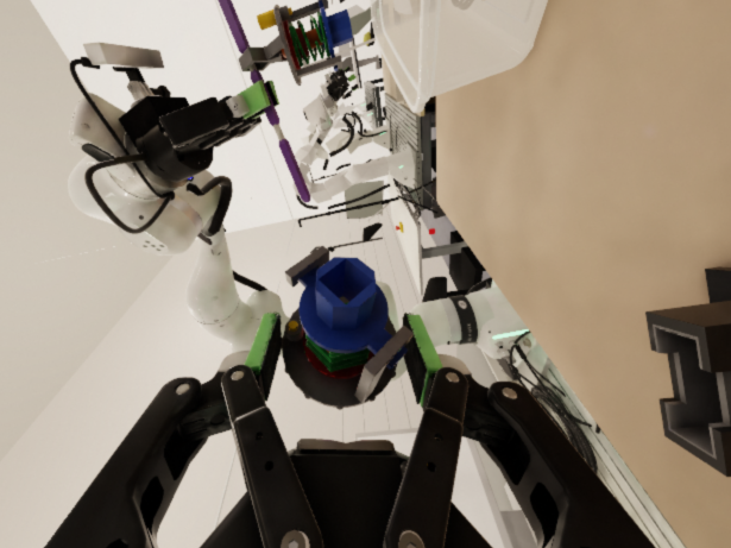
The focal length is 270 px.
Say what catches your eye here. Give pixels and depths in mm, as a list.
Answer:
- rod (234,24): 227 mm
- red flanged disc (335,375): 139 mm
- blue flanged hexagonal cap (342,326): 111 mm

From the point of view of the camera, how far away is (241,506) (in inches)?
2.83

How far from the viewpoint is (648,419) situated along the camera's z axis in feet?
0.890

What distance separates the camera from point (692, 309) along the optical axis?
0.160m

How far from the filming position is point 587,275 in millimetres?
295

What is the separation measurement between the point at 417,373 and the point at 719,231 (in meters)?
0.200

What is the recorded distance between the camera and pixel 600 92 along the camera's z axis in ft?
0.763

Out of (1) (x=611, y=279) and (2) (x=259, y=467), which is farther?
(1) (x=611, y=279)

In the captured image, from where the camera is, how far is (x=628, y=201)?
236 mm

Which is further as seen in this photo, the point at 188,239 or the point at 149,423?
the point at 188,239

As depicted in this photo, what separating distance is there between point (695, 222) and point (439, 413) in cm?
21.6

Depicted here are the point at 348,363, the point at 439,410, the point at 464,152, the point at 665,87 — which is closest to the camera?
the point at 439,410

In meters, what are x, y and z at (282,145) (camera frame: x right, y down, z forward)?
(-0.097, -0.144, 0.280)

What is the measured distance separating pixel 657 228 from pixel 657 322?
0.101 metres

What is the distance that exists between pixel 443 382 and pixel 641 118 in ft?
0.777

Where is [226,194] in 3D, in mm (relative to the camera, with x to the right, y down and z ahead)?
(-266, -151, 461)

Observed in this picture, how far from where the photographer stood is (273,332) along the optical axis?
0.426 feet

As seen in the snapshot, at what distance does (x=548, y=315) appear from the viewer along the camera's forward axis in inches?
14.68
